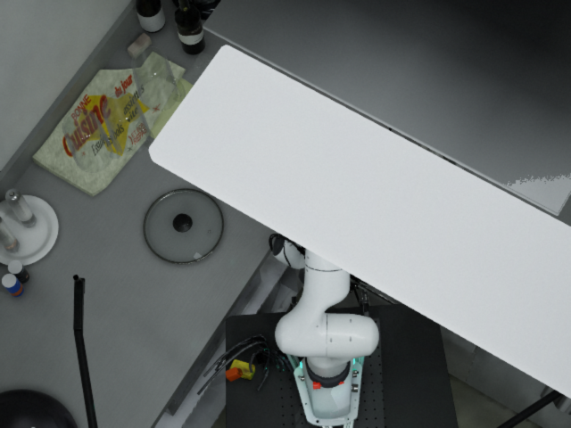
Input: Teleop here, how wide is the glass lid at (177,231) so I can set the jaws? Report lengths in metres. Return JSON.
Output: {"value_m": 0.24}
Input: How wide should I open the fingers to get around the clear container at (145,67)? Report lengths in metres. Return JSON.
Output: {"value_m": 0.12}
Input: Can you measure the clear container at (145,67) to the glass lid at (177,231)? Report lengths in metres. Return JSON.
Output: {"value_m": 0.49}
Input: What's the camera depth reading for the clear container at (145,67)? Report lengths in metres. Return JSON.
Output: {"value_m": 3.55}
